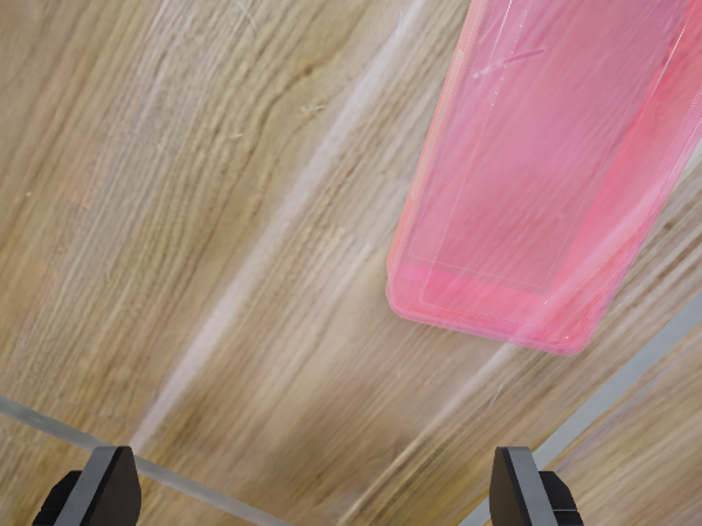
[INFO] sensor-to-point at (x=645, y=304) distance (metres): 0.38
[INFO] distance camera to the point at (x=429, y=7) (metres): 0.30
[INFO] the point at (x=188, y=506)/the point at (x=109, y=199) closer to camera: point at (x=109, y=199)
